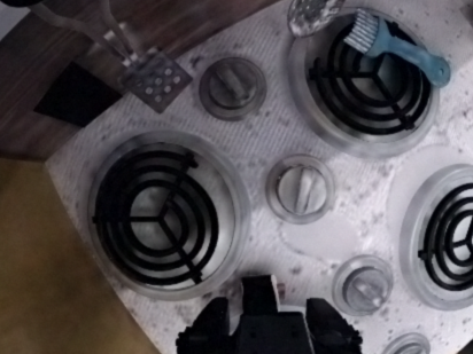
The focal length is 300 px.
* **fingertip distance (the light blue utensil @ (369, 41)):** 8.2 inches
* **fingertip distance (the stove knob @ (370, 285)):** 3.2 inches
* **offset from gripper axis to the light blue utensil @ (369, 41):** 3.1 inches right, 7.5 inches up
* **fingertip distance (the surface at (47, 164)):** 8.9 inches
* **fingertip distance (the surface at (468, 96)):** 10.1 inches
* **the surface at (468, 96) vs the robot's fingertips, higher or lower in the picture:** higher
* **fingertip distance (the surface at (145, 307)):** 4.3 inches
